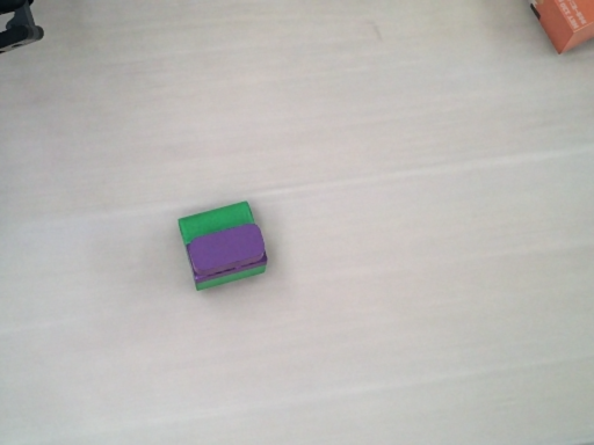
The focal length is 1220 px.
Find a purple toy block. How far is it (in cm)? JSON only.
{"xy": [215, 262], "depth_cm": 99.0}
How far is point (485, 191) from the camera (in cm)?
110.1
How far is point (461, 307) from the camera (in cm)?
107.6
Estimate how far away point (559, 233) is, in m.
1.10
